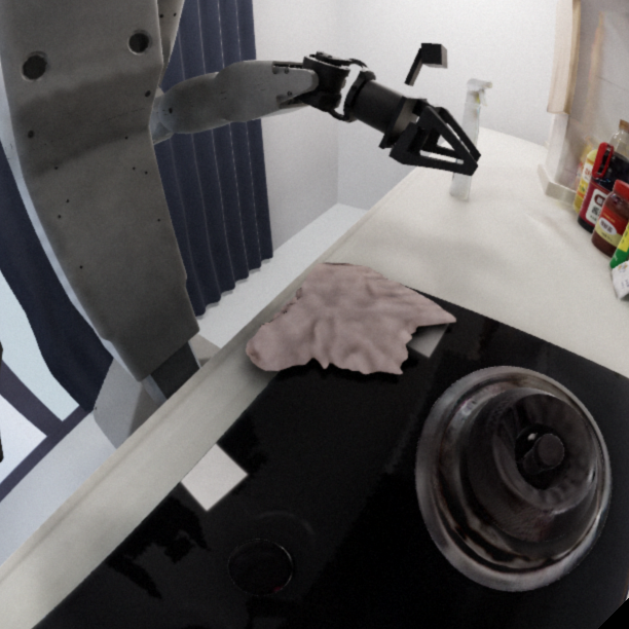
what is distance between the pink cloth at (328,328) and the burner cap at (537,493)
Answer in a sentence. The estimated distance from the burner cap at (537,493) to the pink cloth at (328,328) is 23.1 cm.
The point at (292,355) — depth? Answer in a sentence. In this image, the depth of the point at (292,355) is roughly 27.6 cm.
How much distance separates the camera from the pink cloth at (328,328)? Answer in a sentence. Relative to the camera, the pink cloth at (328,328) sits at a depth of 28.8 cm.
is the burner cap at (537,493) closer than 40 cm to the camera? yes
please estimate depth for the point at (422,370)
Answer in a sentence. The z-distance from the camera to the point at (422,370) is 27.9 cm.
